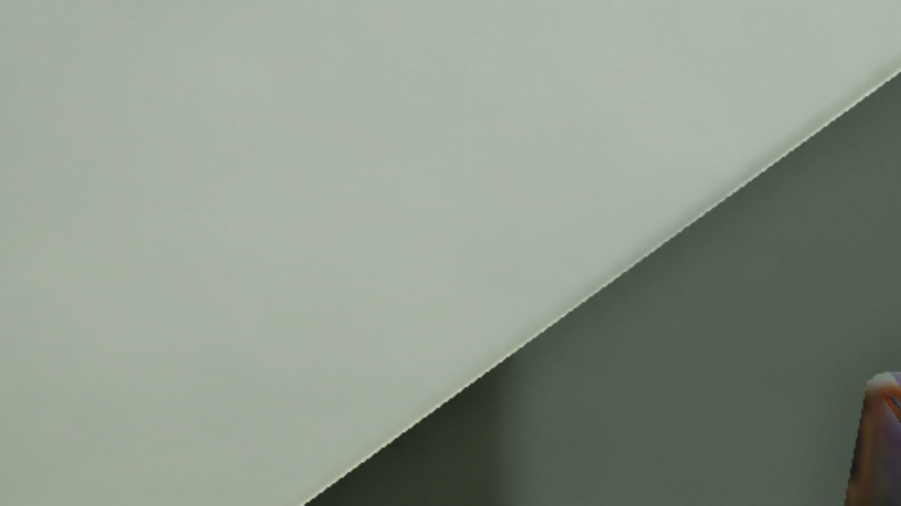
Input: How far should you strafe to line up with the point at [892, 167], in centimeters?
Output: 5.4 cm right
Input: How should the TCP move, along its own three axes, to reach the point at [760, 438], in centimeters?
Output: 4.4 cm right, then 1.4 cm down, then 1.8 cm forward
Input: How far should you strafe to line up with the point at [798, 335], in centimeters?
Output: 4.7 cm right
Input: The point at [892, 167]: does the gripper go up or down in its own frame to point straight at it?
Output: up
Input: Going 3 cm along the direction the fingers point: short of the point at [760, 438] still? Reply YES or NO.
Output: NO
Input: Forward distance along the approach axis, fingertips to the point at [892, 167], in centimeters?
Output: 2.0 cm
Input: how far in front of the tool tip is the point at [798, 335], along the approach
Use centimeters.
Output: 1.9 cm
